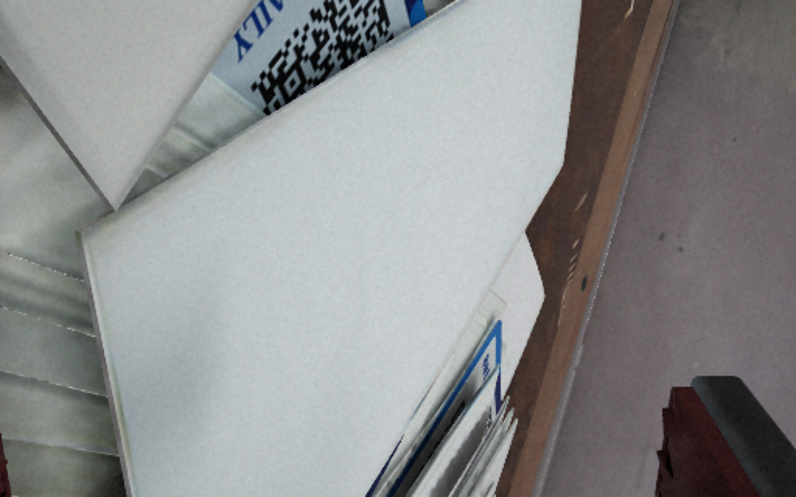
[INFO] forward gap from the gripper tips along the approach axis to the single white card at pixel (314, 306): 44 millimetres
[INFO] forward gap from the gripper tips along the approach axis to the point at (268, 381): 30 millimetres
[INFO] forward gap from the gripper tips along the approach axis to the point at (537, 132): 192 millimetres
[INFO] forward gap from the gripper tips along the approach axis to the point at (748, 103): 369 millimetres
[INFO] lateral gap from the fingertips to the point at (748, 103): Right: 191 millimetres
